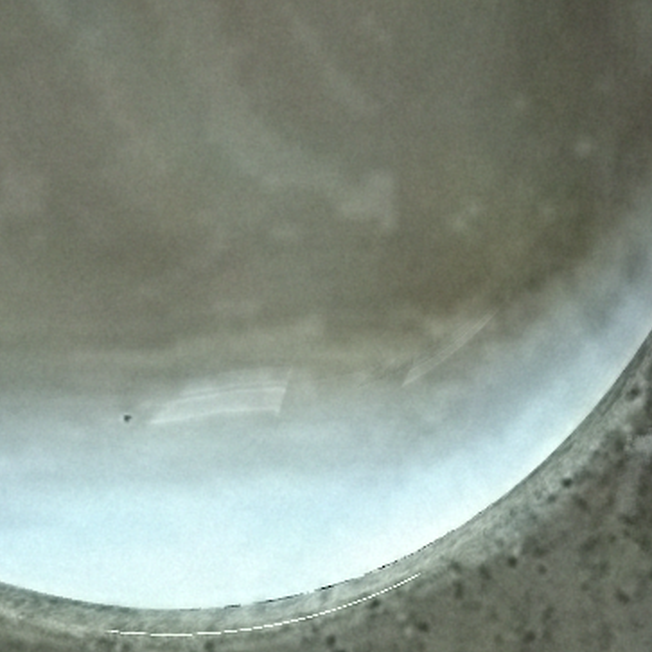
The spot at pixel (534, 18) is at a depth of 39.0 centimetres.
With the spot at pixel (112, 525) set to zero depth, the spot at pixel (503, 290) sits at 5.9 centimetres.
The straight-line distance between the spot at pixel (570, 308) and the spot at pixel (503, 290) is 3.6 centimetres.
In camera coordinates, the spot at pixel (507, 38) has a depth of 39.2 centimetres.
The distance separating the spot at pixel (534, 18) and the spot at pixel (507, 38) is roughly 1.2 centimetres.
The camera depth at the spot at pixel (363, 124) is 39.2 centimetres.
A string stretched from the spot at pixel (363, 124) to the spot at pixel (112, 525) would measure 17.7 centimetres.
Seen from the camera, the spot at pixel (322, 507) lies at a depth of 32.0 centimetres.
